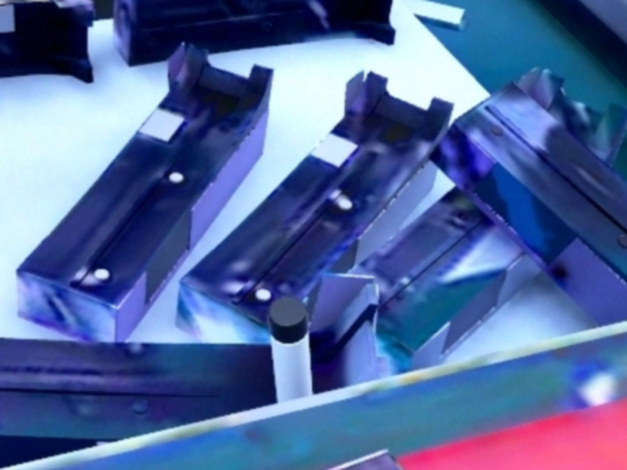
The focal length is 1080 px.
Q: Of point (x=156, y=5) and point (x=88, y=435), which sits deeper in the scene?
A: I think point (x=156, y=5).
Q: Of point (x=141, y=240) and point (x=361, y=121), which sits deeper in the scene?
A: I think point (x=361, y=121).
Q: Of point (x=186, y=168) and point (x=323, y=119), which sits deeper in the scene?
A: I think point (x=323, y=119).
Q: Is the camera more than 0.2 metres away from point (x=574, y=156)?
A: yep
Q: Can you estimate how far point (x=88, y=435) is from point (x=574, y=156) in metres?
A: That's roughly 0.233 metres.
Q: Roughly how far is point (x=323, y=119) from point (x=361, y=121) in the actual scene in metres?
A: 0.061 metres or so.
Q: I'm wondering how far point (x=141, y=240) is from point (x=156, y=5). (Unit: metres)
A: Estimated: 0.179 metres.
